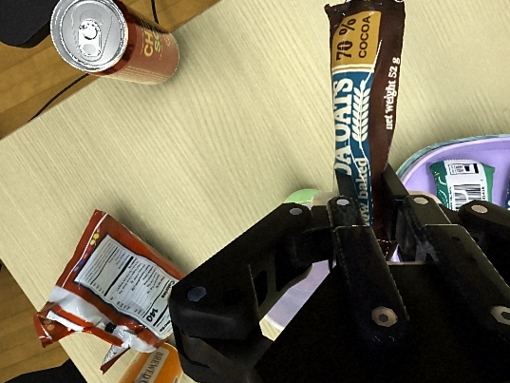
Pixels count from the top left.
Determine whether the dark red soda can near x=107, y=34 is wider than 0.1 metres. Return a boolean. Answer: False
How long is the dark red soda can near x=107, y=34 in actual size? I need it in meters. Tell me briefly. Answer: Around 0.105 metres, longest side.
